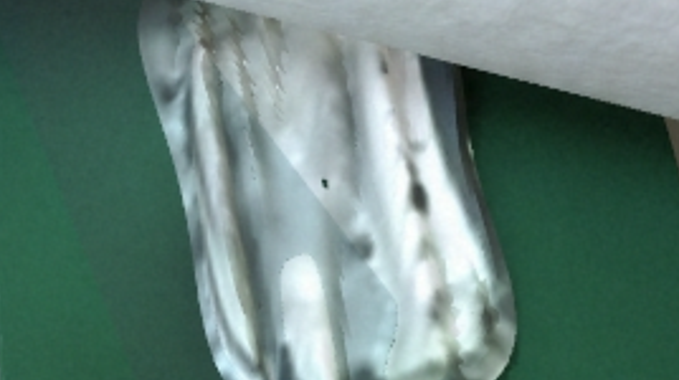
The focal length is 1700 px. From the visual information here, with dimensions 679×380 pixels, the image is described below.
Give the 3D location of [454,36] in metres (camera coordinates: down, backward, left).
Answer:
(-0.024, -0.270, -0.018)

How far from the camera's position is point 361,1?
0.874 ft

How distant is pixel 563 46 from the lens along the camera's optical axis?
0.268 meters

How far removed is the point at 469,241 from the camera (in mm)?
281

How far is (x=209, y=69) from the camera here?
0.288m

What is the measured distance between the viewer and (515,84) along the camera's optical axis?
30.0 cm

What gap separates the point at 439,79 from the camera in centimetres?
29.1

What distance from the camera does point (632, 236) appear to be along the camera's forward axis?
286mm

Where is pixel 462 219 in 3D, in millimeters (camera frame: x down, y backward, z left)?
(5, -282, -20)

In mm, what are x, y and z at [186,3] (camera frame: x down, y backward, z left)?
(-33, -299, 27)

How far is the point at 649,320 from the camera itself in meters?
0.279

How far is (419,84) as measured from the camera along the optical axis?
0.295 metres
